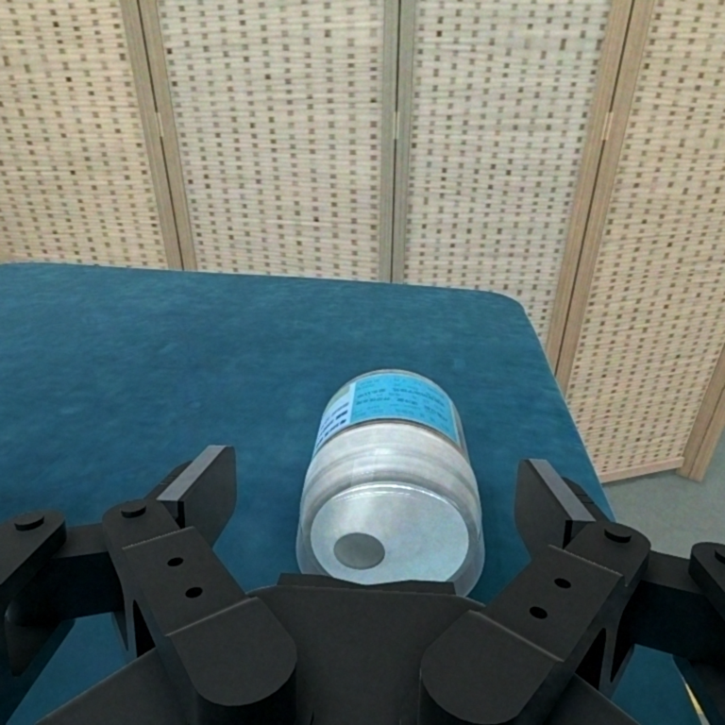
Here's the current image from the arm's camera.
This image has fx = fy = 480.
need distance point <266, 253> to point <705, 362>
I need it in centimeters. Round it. 109 centimeters
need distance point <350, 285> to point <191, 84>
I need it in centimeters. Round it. 68 centimeters
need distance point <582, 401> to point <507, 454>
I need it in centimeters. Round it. 95 centimeters
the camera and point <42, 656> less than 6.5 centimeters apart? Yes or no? No
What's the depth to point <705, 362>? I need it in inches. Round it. 46 inches
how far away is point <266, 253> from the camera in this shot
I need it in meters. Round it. 1.05 meters
